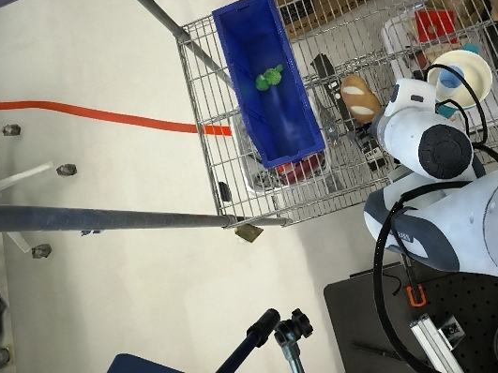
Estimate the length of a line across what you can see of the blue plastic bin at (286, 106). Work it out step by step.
Physical span ≈ 37.1 cm
Edges: (237, 0), (294, 162)
Apparent span = √((294 − 237)² + (162 − 0)²) = 172 px
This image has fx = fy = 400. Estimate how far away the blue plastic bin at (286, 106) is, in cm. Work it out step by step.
Depth = focal length × physical span ÷ apparent span = 400 × 37.1 ÷ 172 = 86.3 cm
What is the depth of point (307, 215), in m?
1.593
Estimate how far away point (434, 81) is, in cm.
87.5
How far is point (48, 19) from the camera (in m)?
2.041
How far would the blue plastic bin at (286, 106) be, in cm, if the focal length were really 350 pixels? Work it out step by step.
Depth = focal length × physical span ÷ apparent span = 350 × 37.1 ÷ 172 = 75.5 cm
